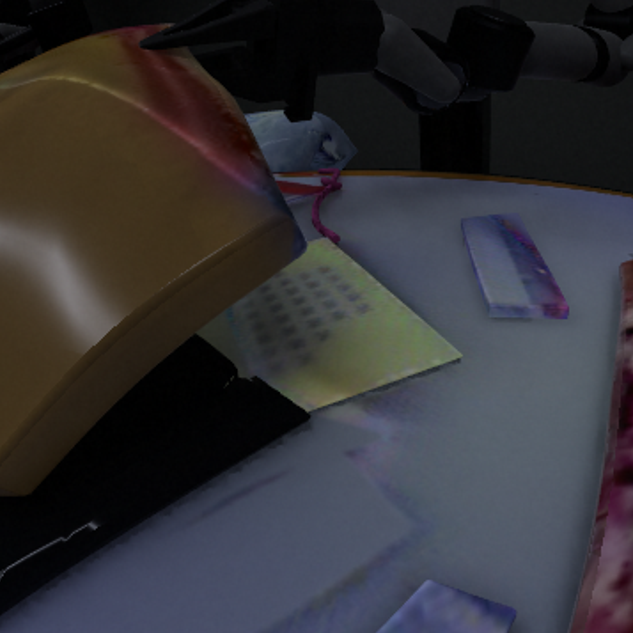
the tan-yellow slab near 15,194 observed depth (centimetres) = 16.0
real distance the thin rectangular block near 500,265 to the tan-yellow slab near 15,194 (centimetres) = 24.9
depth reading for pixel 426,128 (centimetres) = 70.3
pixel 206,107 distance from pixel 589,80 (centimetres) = 42.0
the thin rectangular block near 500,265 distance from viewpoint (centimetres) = 26.6
